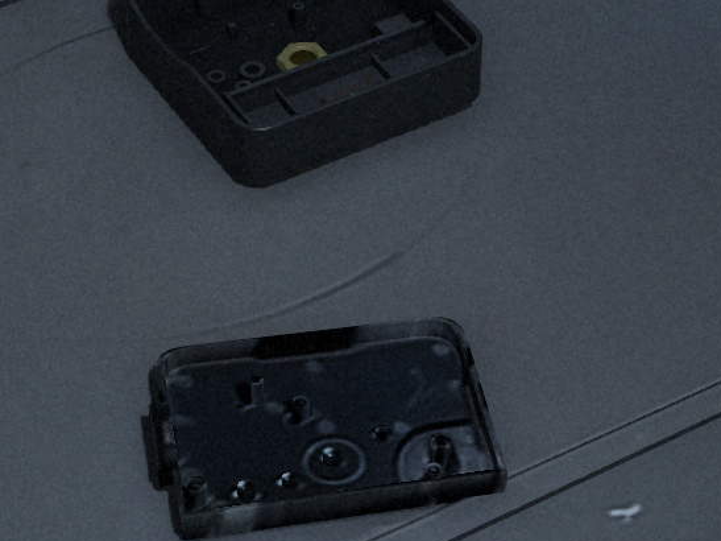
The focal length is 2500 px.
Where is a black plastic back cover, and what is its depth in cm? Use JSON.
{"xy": [269, 409], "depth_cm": 44.9}
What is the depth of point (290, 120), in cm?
48.1
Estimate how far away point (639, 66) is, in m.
0.52
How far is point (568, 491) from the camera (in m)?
0.44
